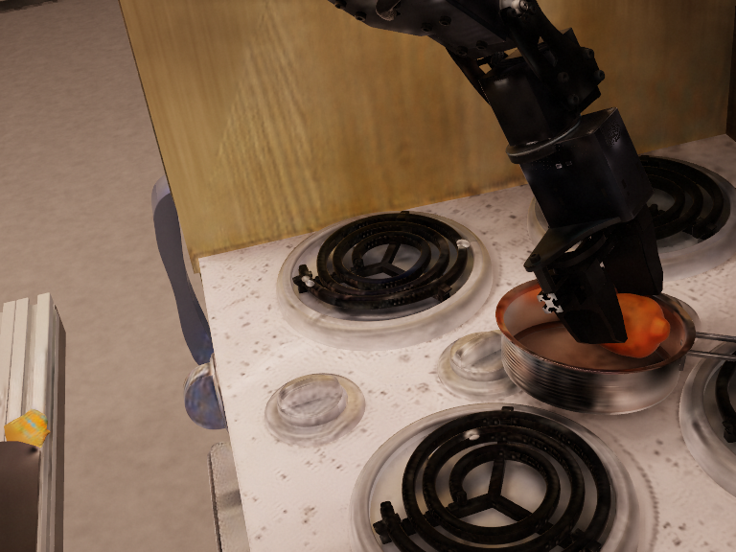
Input: How much further away from here is the point at column 206, row 410 than the stove knob at pixel column 320, row 401? Answer in centimetres. Use a full sentence.
Output: How much farther the point at column 206, row 410 is than the stove knob at pixel column 320, row 401 from the camera: 11.9 centimeters.
Input: Range to the point at column 200, row 524? Answer in centimetres. Use a full sentence.
Output: From the lens, the point at column 200, row 524 is about 131.9 centimeters away.
Input: the panel knob at pixel column 200, row 390 or the point at column 192, row 484 nearer to camera
Use a full sentence.
Output: Between the panel knob at pixel column 200, row 390 and the point at column 192, row 484, the one closer to the camera is the panel knob at pixel column 200, row 390.
Input: Distance to the point at column 94, row 293 exceeds distance to the point at column 363, row 190 by how much? Answer in centimetres. Use a full sentence.
Output: Depth-wise, the point at column 94, row 293 exceeds the point at column 363, row 190 by 108.9 centimeters.
Input: How far into the scene is the point at column 658, row 270, counting from the camera? Answer in centimetres. Use a full sentence.
Output: By my estimate, the point at column 658, row 270 is 53.6 centimeters from the camera.
Input: Please tell me the depth of the point at column 126, row 6 as seen from the camera. Answer in centimetres. Use a full sentence.
Output: The z-distance from the camera to the point at column 126, row 6 is 59.7 centimeters.
Input: Between the panel knob at pixel column 200, row 390 and the point at column 658, row 270, how far is it? Answer in centimetres. Use a full sentence.
Output: The straight-line distance between the point at column 658, row 270 and the panel knob at pixel column 200, row 390 is 28.9 centimeters.
